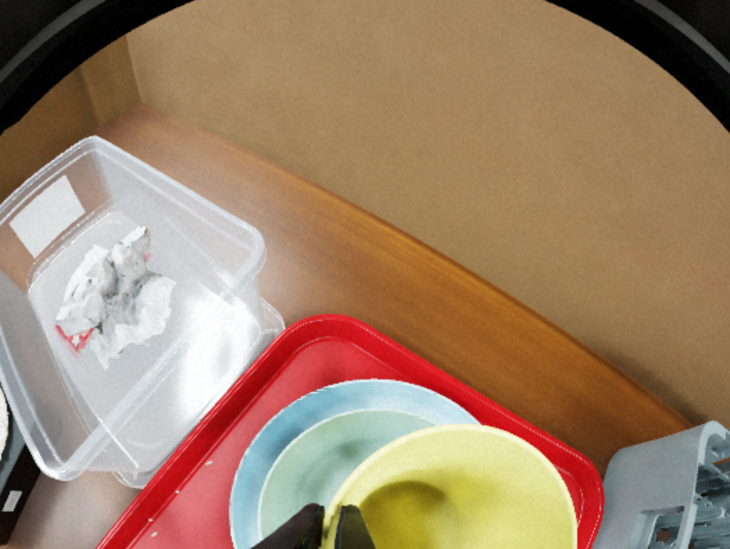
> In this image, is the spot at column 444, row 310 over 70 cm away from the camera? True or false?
False
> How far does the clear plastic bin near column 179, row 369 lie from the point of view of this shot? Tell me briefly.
Its depth is about 15.0 cm.
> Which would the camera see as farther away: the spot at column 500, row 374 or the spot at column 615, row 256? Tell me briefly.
the spot at column 500, row 374
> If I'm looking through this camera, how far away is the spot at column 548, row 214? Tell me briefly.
It's about 23.2 cm away.
